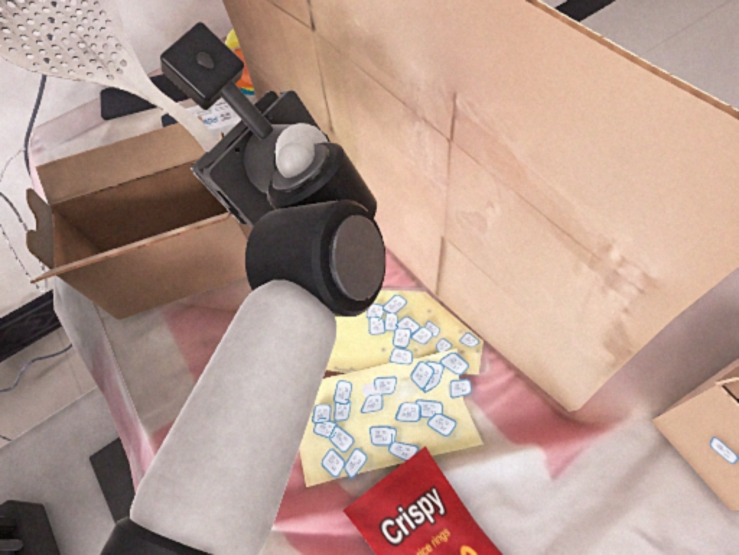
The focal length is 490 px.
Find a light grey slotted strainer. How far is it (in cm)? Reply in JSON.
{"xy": [129, 80], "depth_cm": 47.0}
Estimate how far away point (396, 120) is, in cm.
46.6
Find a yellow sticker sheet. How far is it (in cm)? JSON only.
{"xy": [436, 409], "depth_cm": 57.7}
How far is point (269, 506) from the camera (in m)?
0.21
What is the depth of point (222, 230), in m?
0.60
